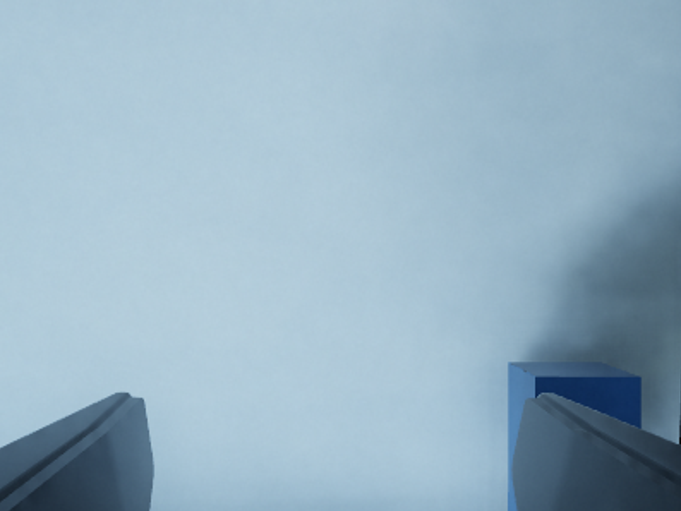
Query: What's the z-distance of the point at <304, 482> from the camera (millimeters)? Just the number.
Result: 152
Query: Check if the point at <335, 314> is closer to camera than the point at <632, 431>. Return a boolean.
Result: false
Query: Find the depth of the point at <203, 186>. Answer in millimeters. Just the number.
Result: 152
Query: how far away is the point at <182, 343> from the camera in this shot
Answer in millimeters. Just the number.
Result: 152
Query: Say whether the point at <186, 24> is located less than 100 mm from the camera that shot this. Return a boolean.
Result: false
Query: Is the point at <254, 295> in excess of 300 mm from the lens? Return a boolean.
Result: false
